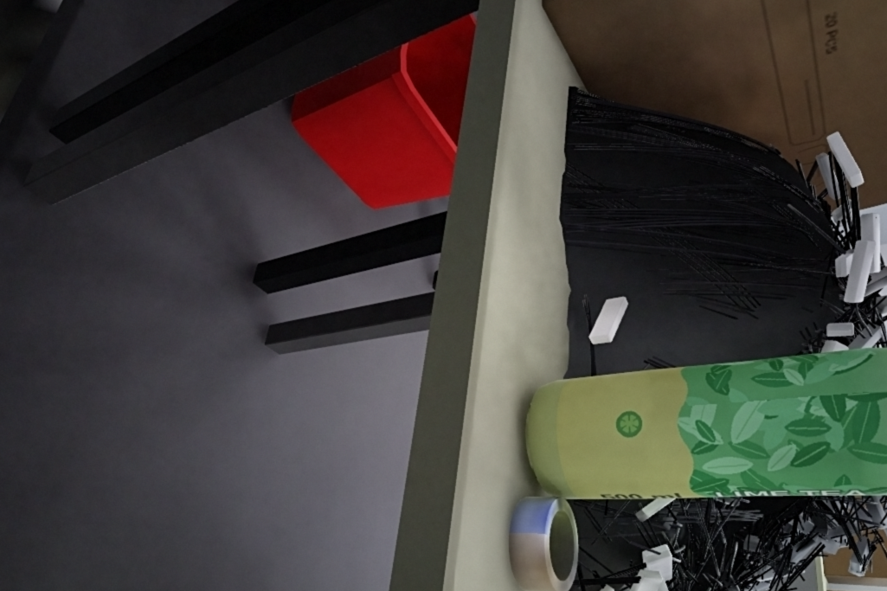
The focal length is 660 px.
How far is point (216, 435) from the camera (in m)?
1.122
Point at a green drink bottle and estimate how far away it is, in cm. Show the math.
Pixel: (678, 446)
Edges: (737, 361), (738, 496)
Size in pixels = √((738 - 737)² + (496 - 361)²) = 135 px
Real size ≈ 6.0 cm
Depth = focal length · real size / size in pixels = 660 · 6.0 / 135 = 29.3 cm
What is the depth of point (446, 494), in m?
0.277
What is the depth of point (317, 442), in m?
1.334
